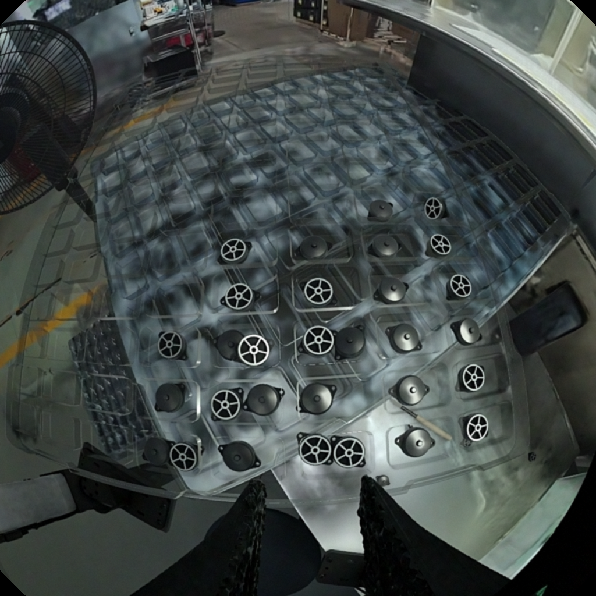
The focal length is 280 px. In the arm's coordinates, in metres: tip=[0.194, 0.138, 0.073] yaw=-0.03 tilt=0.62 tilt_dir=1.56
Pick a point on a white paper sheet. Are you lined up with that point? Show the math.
White paper sheet: at (495, 52)
Spot straight below the gripper: (308, 462)
Error right in the picture ≈ 0.194 m
Error up in the picture ≈ 0.324 m
Picture right, in the arm's axes = (cos(yaw), sin(yaw)) = (cos(-0.03), sin(-0.03)) = (1.000, -0.030)
Picture up, in the arm's axes = (-sin(yaw), cos(yaw)) = (0.030, 1.000)
Move = error right * picture right + error up * picture up = 0.194 * (1.000, -0.030) + 0.324 * (0.030, 1.000) = (0.204, 0.318) m
New position = tip + move = (0.194, 0.138) + (0.204, 0.318) = (0.398, 0.456) m
Distance to move = sqrt(0.204^2 + 0.318^2) = 0.378 m
Lined up (within 0.02 m)? 0.378 >= 0.02, so no
